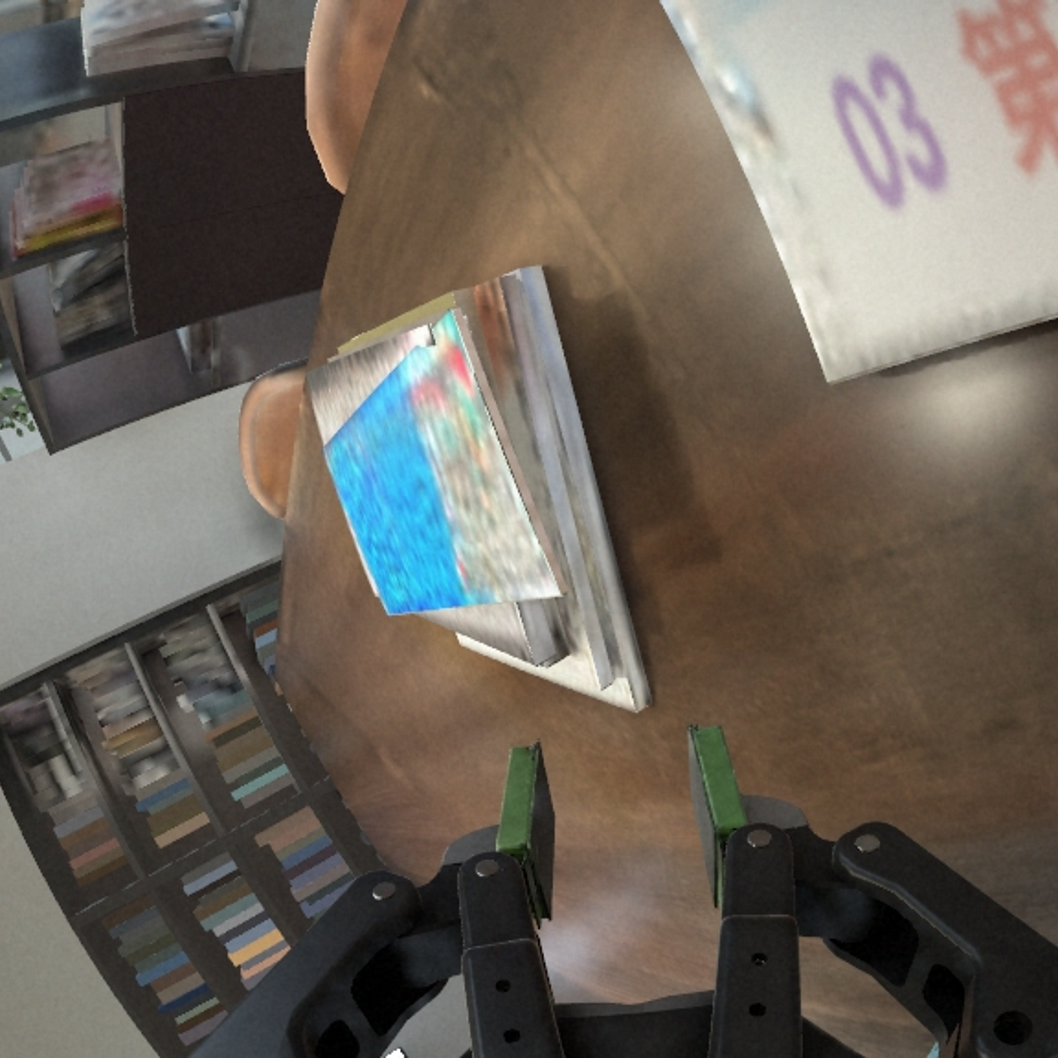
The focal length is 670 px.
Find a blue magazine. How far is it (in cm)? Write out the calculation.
Location: (419, 450)
Edge pixels: (389, 375), (477, 605)
Apparent span = √((477 − 389)² + (605 − 375)²) = 246 px
Physical span ≈ 14.9 cm
Depth = focal length × physical span / apparent span = 670 × 14.9 / 246 = 40.6 cm
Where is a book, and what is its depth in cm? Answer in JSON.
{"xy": [531, 452], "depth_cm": 38.2}
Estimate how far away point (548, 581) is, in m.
0.328
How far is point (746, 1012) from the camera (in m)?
0.070
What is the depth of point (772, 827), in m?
0.110
